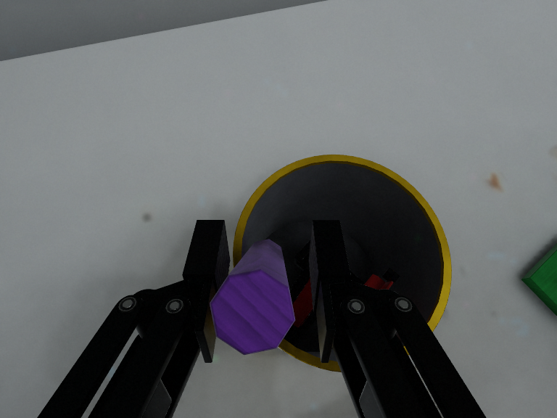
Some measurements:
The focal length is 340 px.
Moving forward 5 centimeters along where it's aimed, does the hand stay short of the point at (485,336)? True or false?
false
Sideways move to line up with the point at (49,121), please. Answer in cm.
left 14.5 centimeters
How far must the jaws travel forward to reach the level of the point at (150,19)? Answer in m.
roughly 0.211 meters
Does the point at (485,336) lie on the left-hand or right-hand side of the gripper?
right
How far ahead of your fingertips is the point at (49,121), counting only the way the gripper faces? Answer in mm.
roughly 132 millimeters
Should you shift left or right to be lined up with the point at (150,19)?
left
